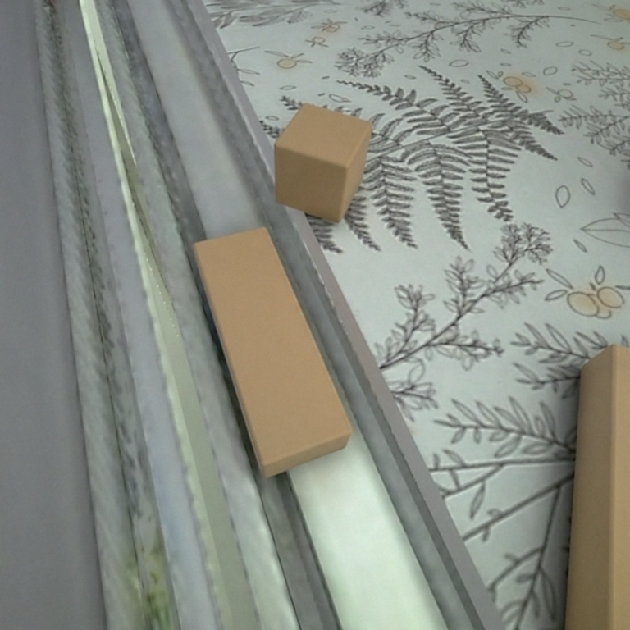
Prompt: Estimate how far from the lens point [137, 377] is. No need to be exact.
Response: In this image, the depth of point [137, 377] is roughly 0.17 m.

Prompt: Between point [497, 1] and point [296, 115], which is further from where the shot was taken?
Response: Of point [296, 115] and point [497, 1], the more distant from the viewpoint is point [497, 1].

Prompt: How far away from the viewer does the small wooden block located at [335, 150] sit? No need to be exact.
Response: The estimated depth of the small wooden block located at [335, 150] from the camera is 0.13 m.

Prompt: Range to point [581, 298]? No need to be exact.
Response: The distance between the lens and point [581, 298] is 0.14 m.

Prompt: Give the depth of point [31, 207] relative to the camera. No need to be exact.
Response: From the look of it, point [31, 207] is 0.18 m from the camera.

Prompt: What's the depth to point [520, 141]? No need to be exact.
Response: The picture puts point [520, 141] at a depth of 0.18 m.

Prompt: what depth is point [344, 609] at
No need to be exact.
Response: The distance between the lens and point [344, 609] is 0.10 m.

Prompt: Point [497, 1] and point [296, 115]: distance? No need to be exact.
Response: Point [497, 1] and point [296, 115] are 0.20 m apart.

